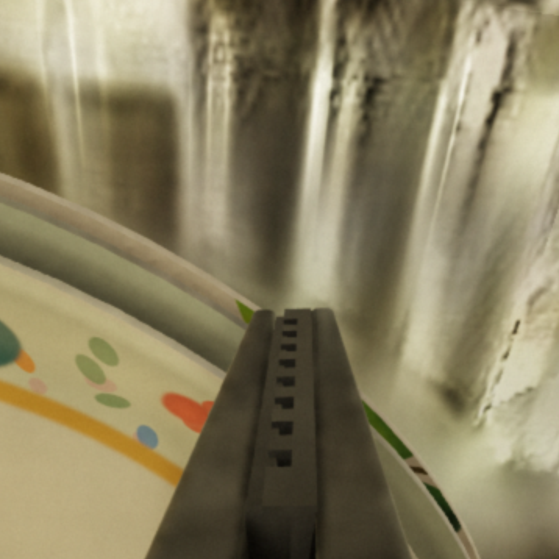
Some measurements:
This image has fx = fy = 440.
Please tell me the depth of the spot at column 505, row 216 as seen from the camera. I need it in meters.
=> 0.085 m or so.
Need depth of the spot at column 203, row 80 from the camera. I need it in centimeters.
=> Approximately 8.2 cm.
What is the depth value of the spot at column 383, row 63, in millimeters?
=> That's 79 mm.
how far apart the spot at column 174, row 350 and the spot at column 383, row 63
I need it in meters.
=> Estimated: 0.060 m.
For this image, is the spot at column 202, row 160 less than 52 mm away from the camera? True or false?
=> False
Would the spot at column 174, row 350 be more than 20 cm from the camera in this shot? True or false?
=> False
